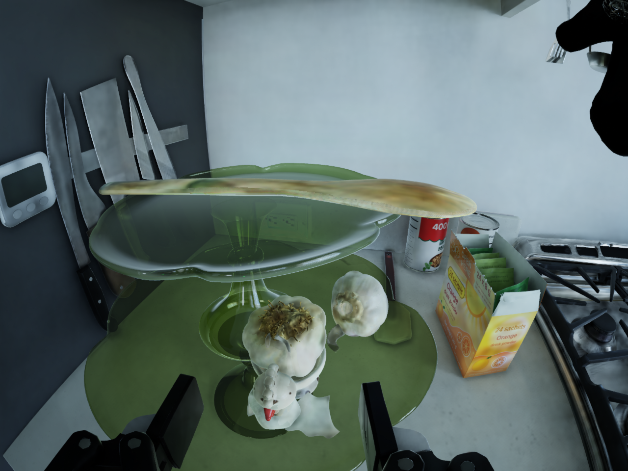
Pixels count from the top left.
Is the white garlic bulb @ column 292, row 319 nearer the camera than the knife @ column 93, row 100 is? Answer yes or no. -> Yes
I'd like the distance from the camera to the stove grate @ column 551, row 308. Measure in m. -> Estimated at 0.345m.
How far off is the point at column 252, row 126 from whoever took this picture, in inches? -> Roughly 22.6in.
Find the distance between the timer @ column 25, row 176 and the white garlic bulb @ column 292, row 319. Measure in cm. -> About 31.6cm, straight-line.
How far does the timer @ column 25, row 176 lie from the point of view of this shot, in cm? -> 20.3cm or so.
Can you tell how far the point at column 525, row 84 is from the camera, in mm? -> Around 408mm.
